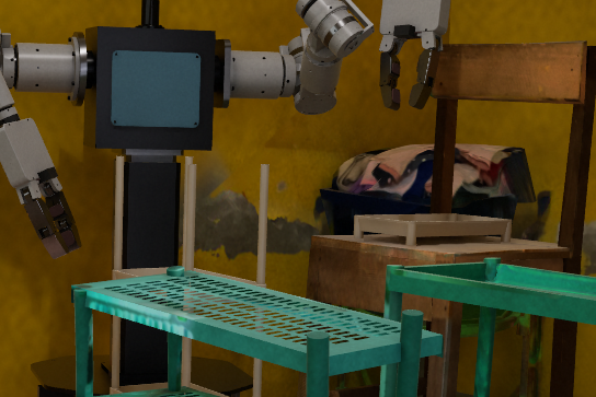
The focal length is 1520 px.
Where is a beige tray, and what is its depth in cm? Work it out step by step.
Position in the image: (394, 222)
Opposite edges: (354, 230), (511, 227)
Span in pixels = sqrt((511 - 354)^2 + (230 - 227)^2) = 157 px
True span ≈ 36.4 cm
Distance from the camera = focal length * true span / span in pixels = 1520 * 36.4 / 157 = 352.4 cm
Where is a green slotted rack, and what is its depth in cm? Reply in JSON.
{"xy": [317, 355], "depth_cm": 196.4}
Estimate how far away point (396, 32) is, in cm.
331.5
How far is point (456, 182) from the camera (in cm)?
425.8
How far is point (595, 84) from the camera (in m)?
3.348
